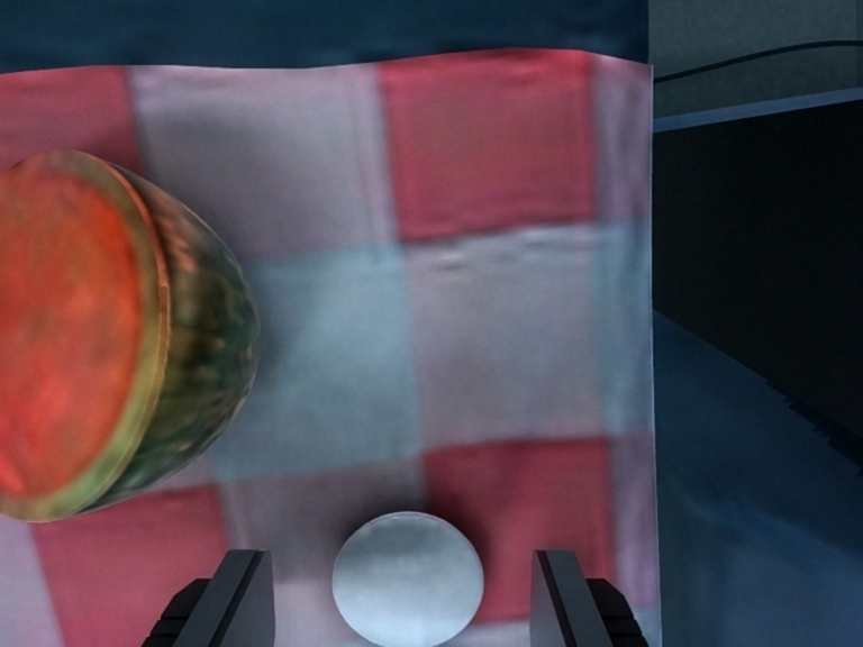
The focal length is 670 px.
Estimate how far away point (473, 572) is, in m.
0.13
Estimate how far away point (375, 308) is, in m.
0.13
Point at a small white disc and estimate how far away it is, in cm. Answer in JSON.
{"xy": [390, 557], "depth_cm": 12.7}
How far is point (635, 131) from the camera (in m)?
0.12
